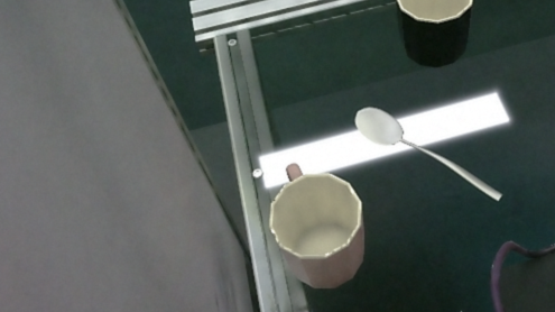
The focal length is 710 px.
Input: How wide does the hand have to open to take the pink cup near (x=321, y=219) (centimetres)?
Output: 8.0 centimetres.
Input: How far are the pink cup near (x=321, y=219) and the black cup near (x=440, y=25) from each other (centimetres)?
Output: 22.9 centimetres.
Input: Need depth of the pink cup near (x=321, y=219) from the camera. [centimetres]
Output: 68.9 centimetres.
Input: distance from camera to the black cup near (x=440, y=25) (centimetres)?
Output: 72.9 centimetres.
